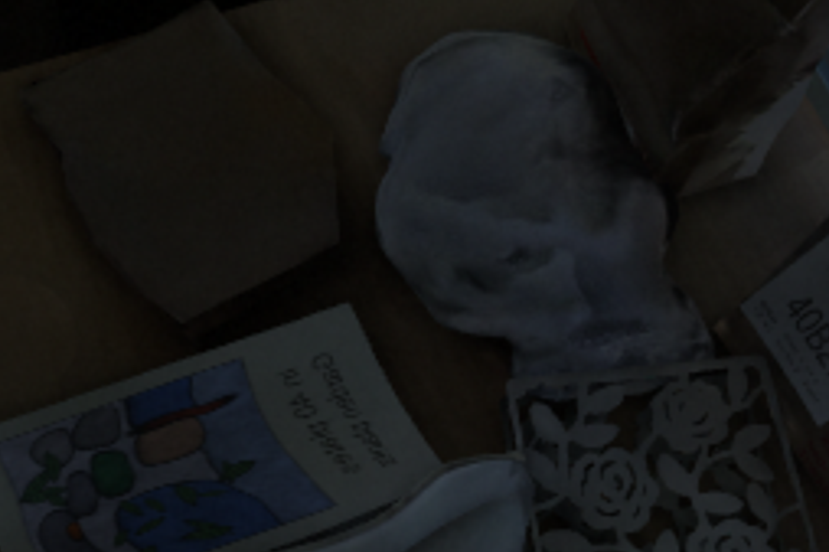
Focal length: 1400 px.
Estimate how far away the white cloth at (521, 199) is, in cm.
82.9
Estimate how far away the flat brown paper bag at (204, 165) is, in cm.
75.5
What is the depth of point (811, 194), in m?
0.90
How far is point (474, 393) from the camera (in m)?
0.77
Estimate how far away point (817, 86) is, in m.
0.98
